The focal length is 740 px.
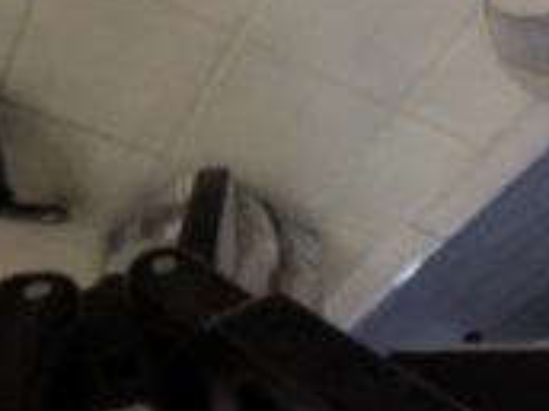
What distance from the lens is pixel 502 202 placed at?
187.9 cm

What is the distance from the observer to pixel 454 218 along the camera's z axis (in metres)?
0.532

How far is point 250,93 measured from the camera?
0.451m

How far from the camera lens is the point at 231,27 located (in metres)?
0.415

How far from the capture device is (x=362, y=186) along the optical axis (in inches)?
20.17

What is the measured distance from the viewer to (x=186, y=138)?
48.1 centimetres

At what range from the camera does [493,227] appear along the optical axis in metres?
1.954

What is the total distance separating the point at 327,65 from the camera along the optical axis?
1.424 feet
